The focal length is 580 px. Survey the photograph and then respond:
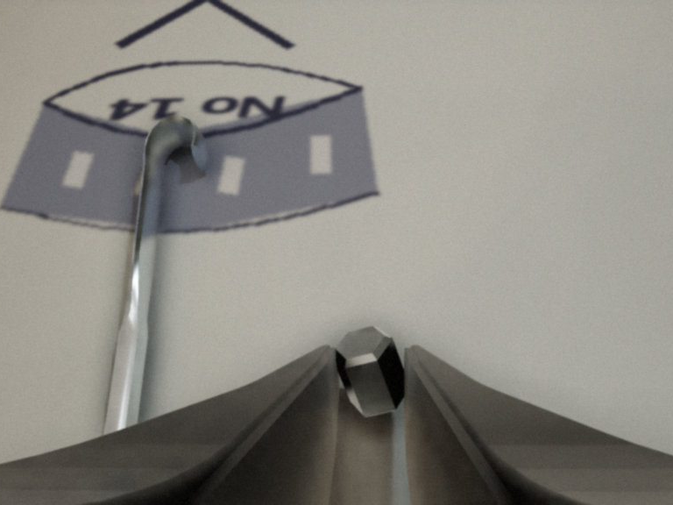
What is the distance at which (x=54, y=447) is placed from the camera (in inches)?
4.46

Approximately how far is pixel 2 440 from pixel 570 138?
5.63 inches

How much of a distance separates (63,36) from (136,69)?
2.6cm

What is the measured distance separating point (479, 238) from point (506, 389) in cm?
3.5

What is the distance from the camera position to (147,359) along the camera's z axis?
0.398 feet

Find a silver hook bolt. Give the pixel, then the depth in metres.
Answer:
[145,245], 0.125 metres

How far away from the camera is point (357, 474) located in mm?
108

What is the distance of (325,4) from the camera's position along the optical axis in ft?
0.570

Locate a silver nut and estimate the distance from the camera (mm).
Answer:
(367, 360), 95 mm

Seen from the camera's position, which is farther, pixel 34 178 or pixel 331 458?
pixel 34 178

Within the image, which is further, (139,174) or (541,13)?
(541,13)

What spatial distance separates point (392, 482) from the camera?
107mm

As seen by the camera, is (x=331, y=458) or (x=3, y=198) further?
(x=3, y=198)

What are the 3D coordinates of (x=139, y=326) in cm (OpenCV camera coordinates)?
(-3.8, 1.4, 11.7)

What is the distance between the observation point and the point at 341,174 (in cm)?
14.3

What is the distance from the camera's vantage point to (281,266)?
0.131m

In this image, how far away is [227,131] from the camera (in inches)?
5.92

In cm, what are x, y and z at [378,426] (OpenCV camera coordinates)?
(0.8, 3.4, 11.3)

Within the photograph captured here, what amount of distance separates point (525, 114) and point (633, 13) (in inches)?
2.22
